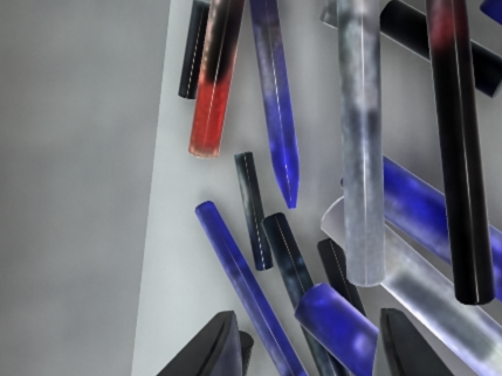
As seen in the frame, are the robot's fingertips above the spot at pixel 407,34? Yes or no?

No.

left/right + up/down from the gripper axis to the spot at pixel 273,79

1.3 centimetres to the left, 2.0 centimetres up.

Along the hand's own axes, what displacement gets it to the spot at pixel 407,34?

2.9 centimetres to the right, 4.0 centimetres up, 8.0 centimetres forward.

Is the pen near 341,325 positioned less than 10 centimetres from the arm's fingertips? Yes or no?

Yes.

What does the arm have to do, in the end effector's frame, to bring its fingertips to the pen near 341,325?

1.0 centimetres to the right, 4.5 centimetres down, 5.0 centimetres forward.

